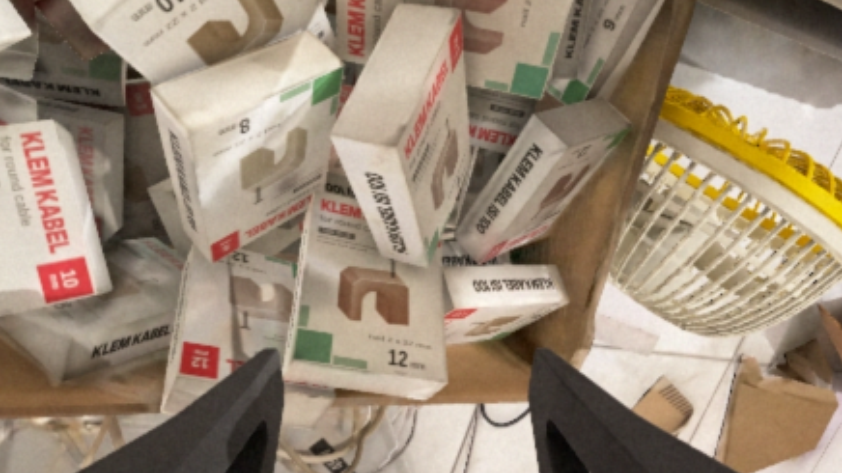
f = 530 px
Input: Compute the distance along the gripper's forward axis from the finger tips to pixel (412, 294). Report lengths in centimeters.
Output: 11.7 cm
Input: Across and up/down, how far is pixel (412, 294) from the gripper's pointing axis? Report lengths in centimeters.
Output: right: 0.2 cm, then down: 6.0 cm
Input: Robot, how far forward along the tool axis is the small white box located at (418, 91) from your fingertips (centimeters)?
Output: 9.4 cm
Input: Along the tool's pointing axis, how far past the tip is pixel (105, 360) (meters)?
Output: 0.095 m
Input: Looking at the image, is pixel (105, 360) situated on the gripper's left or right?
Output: left
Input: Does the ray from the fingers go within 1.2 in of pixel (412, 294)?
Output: nope
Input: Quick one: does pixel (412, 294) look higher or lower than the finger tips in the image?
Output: higher
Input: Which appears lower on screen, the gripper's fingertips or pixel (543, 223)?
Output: the gripper's fingertips
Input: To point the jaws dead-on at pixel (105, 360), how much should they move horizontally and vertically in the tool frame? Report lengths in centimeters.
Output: left: 13.3 cm, then down: 7.7 cm
